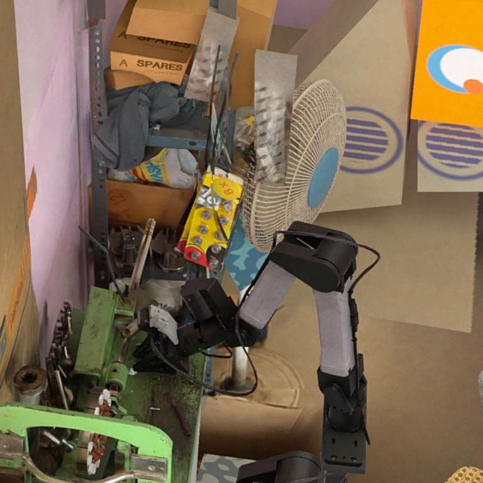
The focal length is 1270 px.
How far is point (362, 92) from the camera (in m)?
3.56
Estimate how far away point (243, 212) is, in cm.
272.8
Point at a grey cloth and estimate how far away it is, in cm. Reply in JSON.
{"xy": [127, 109], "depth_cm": 265.1}
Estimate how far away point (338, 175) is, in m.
3.77
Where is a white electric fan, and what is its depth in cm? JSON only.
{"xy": [319, 175], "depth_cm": 277.0}
